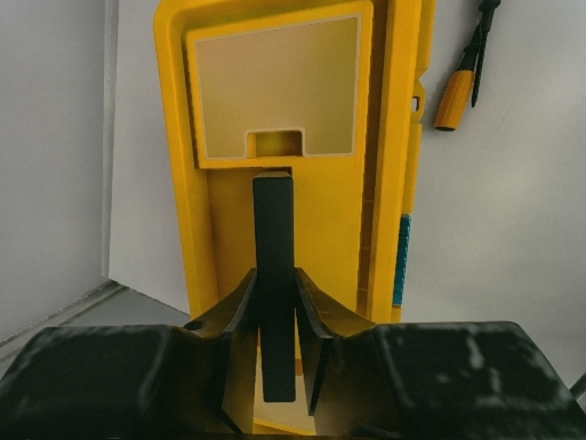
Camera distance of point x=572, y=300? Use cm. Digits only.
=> 30.7
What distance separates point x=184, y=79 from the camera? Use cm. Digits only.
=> 15.5
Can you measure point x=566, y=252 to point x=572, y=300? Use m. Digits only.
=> 0.059
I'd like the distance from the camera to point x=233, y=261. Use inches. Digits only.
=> 7.7
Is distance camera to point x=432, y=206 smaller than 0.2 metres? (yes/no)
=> No.
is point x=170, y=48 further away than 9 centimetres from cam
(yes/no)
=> Yes.
